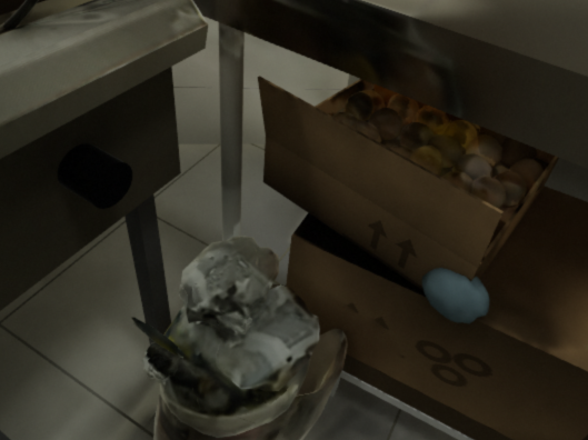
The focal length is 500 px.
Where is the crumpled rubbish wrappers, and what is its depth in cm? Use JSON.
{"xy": [230, 372], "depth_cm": 77.5}
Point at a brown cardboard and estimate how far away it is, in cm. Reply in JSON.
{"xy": [529, 328], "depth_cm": 78.4}
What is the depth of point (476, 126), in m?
1.008
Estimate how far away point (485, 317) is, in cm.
79.1
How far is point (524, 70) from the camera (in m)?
0.511
